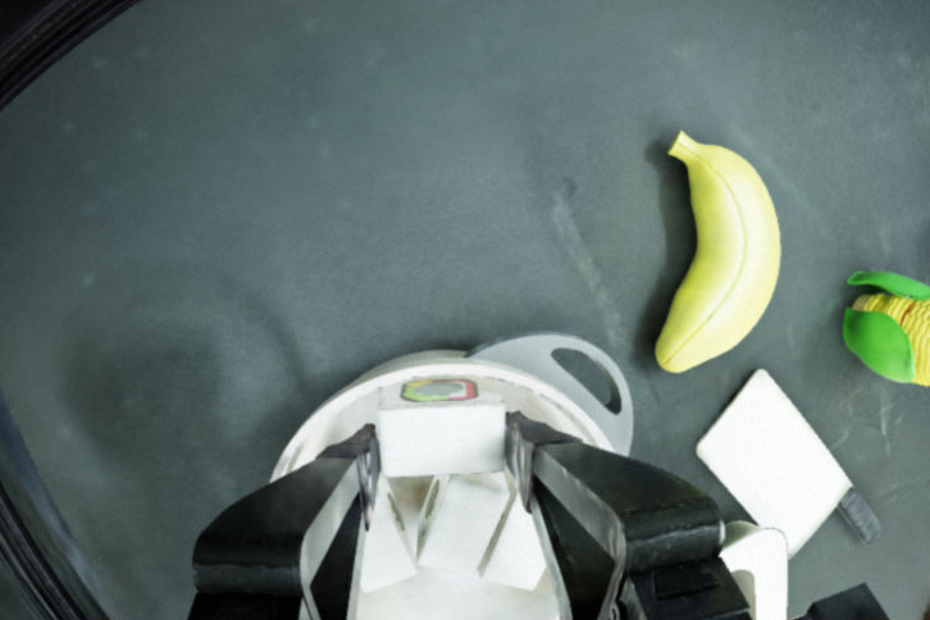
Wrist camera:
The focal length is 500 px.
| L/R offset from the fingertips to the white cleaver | 180mm right. |
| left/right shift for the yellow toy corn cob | 206mm right. |
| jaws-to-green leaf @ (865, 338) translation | 198mm right, 20mm up, 24mm forward. |
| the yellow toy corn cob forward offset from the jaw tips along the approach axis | 23mm. |
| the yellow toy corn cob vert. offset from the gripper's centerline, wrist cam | 39mm up. |
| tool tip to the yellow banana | 124mm. |
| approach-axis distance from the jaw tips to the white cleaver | 21mm. |
